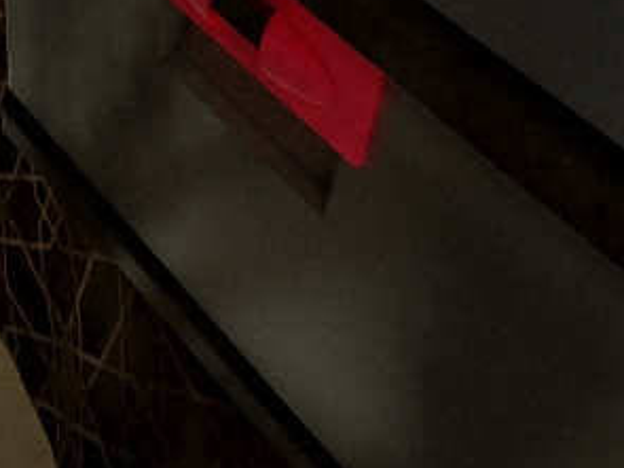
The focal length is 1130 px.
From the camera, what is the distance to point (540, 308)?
0.267 metres

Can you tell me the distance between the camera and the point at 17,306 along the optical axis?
1.897 feet

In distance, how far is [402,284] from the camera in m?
0.304

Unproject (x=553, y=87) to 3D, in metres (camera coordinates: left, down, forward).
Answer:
(-0.048, -0.030, 0.236)

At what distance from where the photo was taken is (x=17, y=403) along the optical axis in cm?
87.4

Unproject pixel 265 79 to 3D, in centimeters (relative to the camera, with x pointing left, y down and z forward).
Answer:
(1.3, -4.3, 31.1)

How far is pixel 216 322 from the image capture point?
40.0 centimetres

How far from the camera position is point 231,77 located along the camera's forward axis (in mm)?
343

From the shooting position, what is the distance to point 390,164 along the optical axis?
0.287 metres

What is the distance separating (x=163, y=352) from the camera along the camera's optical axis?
45.5 centimetres

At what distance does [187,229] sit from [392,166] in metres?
0.121

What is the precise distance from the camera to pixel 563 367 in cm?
26.9

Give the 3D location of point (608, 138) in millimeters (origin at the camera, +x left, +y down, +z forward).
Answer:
(-60, -20, 241)
